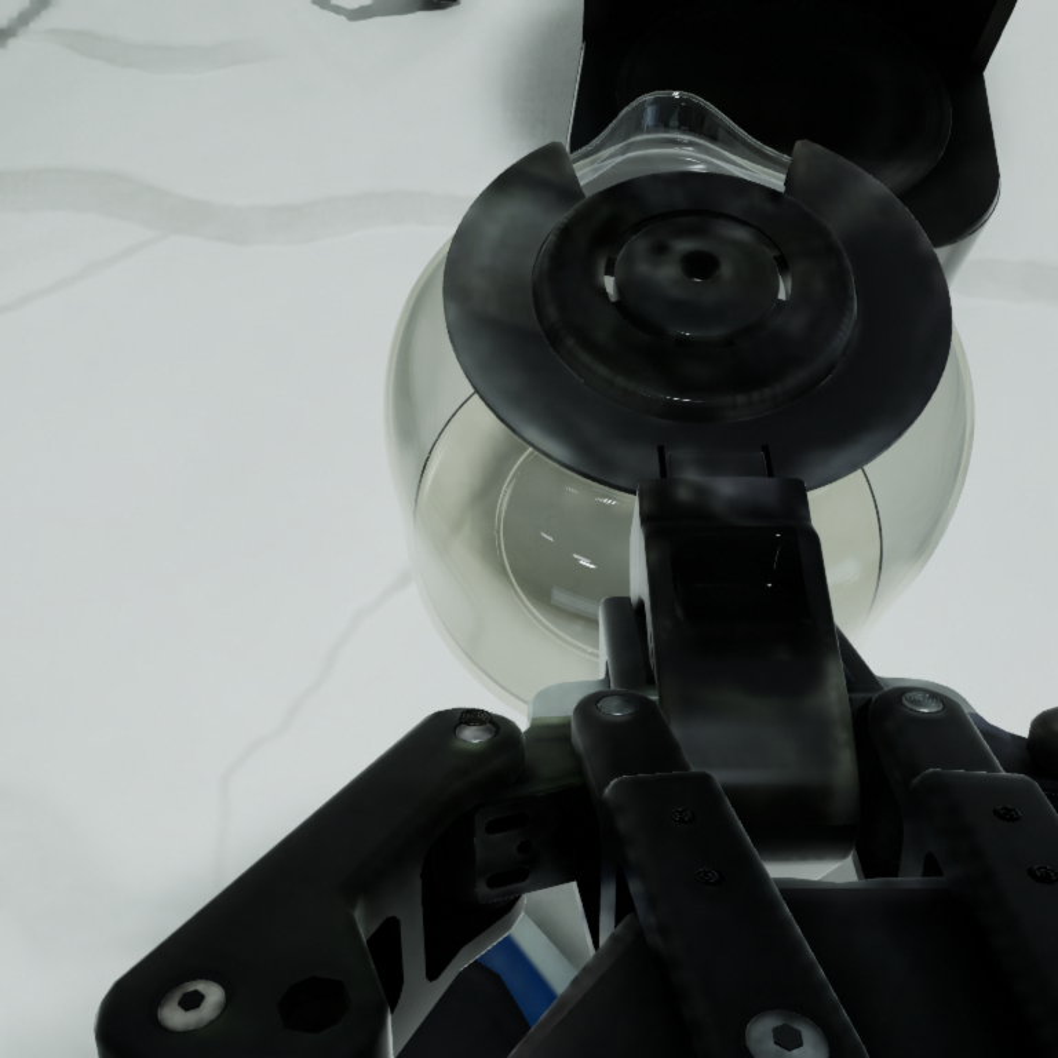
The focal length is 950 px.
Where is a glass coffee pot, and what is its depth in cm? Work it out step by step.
Location: (747, 416)
Opposite edges: (384, 380), (936, 547)
Apparent span = √((936 - 384)² + (547 - 380)²) = 577 px
True span ≈ 10.9 cm
Distance = focal length · true span / apparent span = 950 · 10.9 / 577 = 17.9 cm
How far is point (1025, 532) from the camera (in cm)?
29.8
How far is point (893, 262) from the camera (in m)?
0.18
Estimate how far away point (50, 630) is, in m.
0.29
